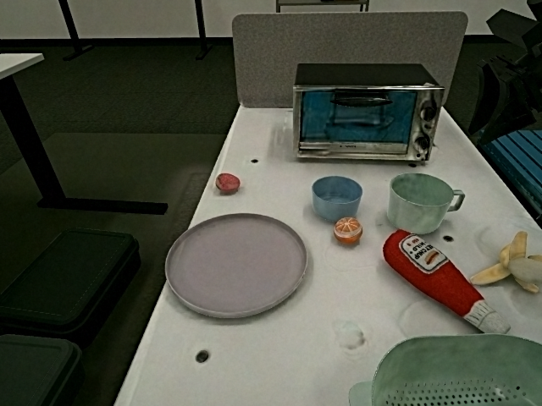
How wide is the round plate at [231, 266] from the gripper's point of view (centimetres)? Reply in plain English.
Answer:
Around 27.4 centimetres across.
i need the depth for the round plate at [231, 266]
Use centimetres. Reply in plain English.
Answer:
About 68.8 centimetres from the camera.
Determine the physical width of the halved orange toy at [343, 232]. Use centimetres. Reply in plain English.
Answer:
Probably around 5.7 centimetres.
